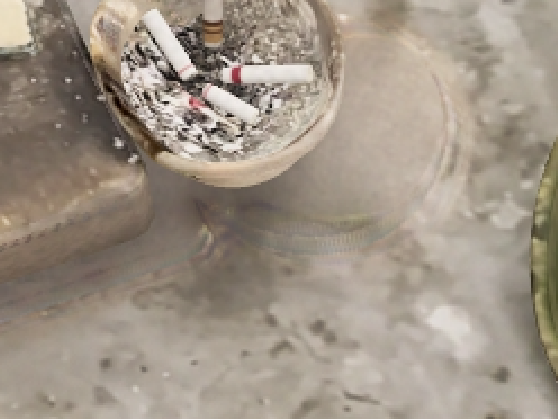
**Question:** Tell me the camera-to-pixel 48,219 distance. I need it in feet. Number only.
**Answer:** 5.3

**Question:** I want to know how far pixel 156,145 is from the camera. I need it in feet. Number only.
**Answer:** 5.4

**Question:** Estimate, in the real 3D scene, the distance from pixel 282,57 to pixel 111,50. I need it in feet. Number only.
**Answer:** 0.2

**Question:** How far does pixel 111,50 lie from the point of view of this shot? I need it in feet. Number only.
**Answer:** 5.4

